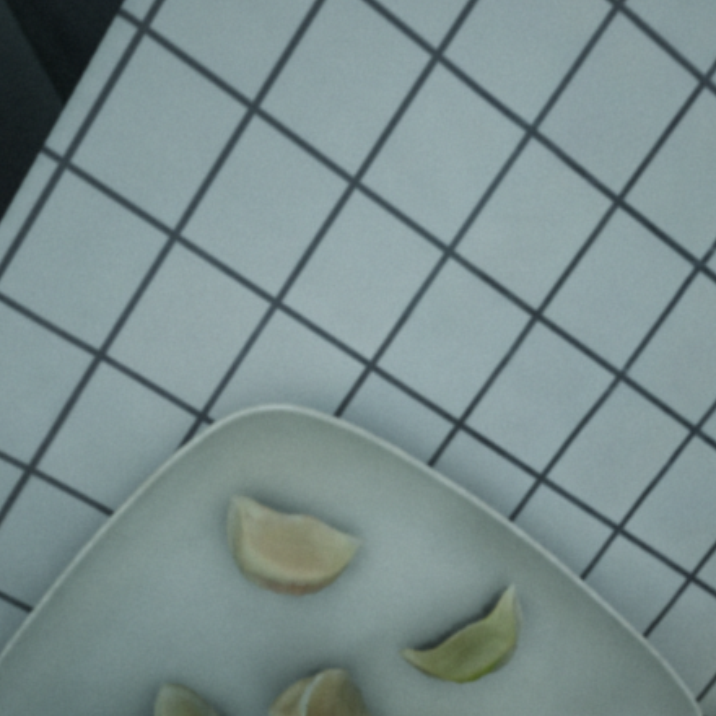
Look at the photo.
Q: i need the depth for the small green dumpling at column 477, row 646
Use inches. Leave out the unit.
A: 8.7
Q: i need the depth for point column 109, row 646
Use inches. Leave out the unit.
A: 8.5
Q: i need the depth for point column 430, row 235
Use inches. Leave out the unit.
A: 8.5
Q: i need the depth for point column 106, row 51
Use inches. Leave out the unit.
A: 7.6
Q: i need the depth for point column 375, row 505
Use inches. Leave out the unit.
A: 8.6
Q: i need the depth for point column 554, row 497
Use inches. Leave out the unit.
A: 9.4
